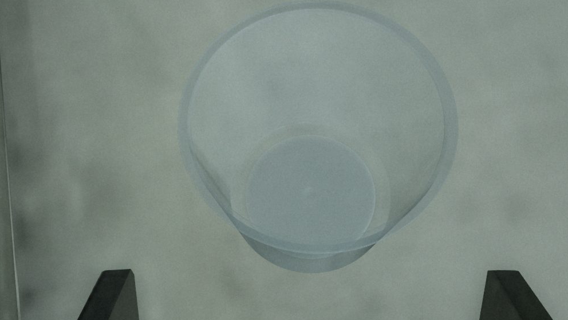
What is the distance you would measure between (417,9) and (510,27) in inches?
1.47

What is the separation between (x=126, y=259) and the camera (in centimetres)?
18.7

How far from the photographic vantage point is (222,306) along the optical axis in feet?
0.592

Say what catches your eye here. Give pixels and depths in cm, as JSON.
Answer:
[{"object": "clear plastic cup", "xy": [286, 101], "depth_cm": 18.8}]

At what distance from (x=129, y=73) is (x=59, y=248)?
7.2 cm

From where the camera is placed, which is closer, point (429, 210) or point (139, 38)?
point (429, 210)

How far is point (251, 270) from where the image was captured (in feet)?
0.606

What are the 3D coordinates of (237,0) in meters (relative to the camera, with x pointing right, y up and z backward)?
(-0.019, 0.066, -0.226)

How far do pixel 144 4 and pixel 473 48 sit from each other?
136mm

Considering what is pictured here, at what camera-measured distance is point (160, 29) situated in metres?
0.222

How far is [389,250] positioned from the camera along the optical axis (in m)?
0.186

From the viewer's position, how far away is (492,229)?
18.8 cm

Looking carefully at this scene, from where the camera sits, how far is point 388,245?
7.36 inches

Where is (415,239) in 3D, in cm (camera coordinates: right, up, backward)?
(4.6, -2.7, -18.8)

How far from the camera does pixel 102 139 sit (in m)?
0.204

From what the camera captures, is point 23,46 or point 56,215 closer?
point 56,215
